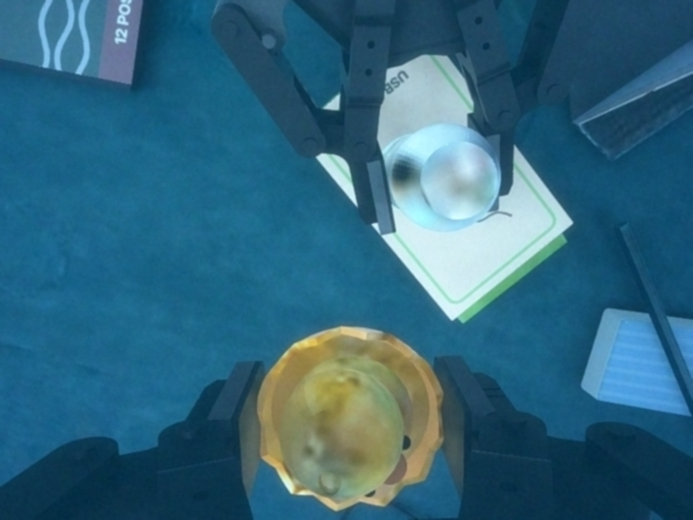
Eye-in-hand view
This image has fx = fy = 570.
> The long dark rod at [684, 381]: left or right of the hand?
right
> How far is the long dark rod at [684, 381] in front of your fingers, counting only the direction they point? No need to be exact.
6 inches
